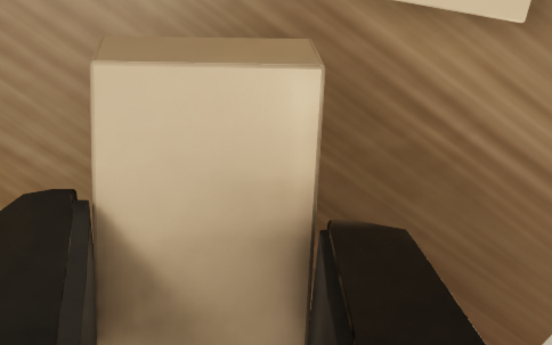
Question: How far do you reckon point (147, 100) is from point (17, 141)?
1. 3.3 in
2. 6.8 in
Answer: 1. 3.3 in

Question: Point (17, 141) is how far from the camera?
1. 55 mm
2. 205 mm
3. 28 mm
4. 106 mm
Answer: 2. 205 mm

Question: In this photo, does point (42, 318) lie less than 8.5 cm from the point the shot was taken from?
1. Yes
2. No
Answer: 2. No

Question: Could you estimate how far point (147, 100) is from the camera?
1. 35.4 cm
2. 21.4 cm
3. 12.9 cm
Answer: 3. 12.9 cm

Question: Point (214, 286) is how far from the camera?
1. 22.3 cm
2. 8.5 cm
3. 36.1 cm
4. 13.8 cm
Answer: 4. 13.8 cm

